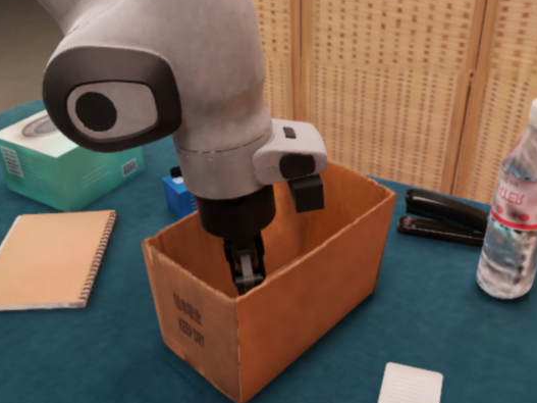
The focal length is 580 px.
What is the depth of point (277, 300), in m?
0.539
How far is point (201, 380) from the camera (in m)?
0.621
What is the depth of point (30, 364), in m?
0.659
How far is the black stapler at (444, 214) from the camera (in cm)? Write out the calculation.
True span: about 5.7 cm
Endpoints: (438, 240), (448, 198)
Span in the image = sqrt((448 - 438)^2 + (240 - 198)^2) = 43 px
Depth = focal length * true span / span in the image = 580 * 5.7 / 43 = 76.9 cm
